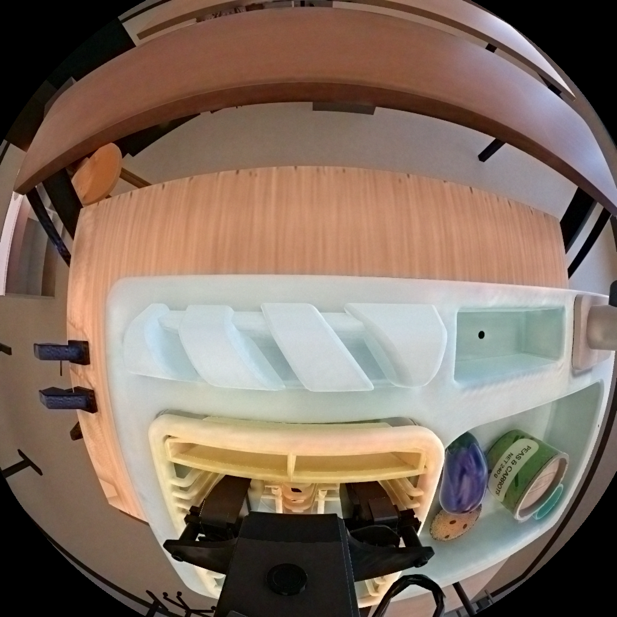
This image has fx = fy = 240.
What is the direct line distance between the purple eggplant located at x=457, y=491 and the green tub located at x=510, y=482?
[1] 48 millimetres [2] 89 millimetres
1

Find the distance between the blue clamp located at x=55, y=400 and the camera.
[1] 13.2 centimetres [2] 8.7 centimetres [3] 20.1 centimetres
1

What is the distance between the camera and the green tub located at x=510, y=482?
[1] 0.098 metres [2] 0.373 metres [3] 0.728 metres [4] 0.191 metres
1

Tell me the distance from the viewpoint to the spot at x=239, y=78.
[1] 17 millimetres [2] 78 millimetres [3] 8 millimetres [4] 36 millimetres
2

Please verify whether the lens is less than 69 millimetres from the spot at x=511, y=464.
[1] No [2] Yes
1

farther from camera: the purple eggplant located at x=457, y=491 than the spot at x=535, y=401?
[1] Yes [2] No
1

